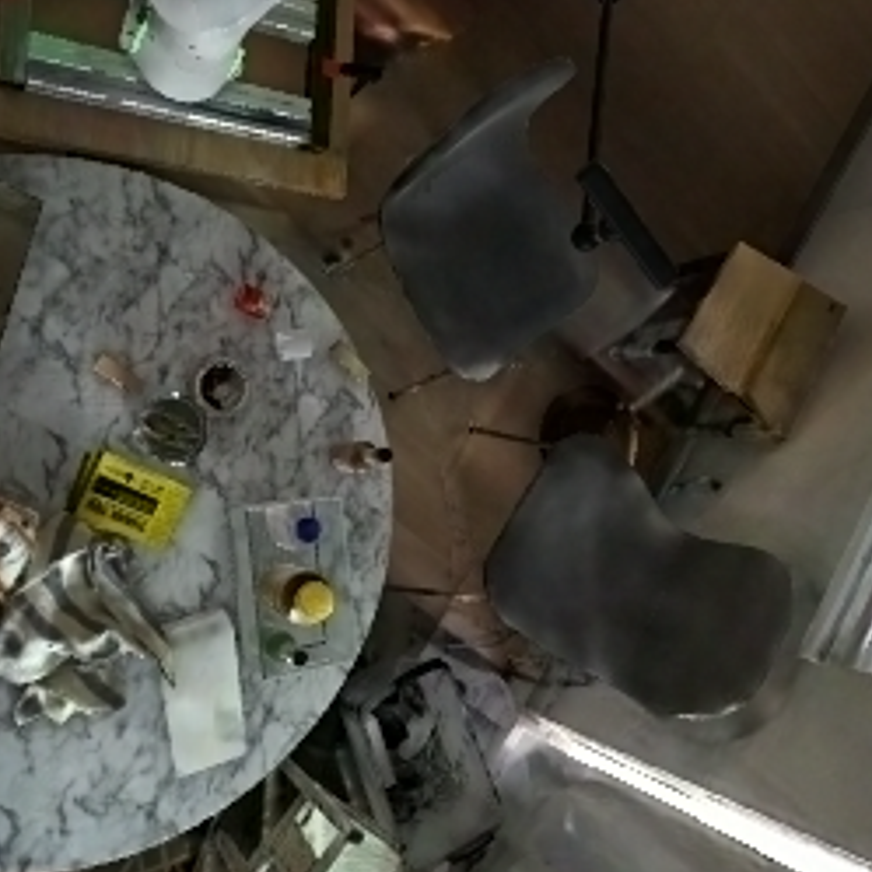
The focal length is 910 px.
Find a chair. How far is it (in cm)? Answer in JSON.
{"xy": [639, 583], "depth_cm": 217.2}
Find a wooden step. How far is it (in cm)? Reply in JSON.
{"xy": [709, 344], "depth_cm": 247.1}
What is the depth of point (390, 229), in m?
1.880
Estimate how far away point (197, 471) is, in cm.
141.6
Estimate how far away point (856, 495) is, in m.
2.138
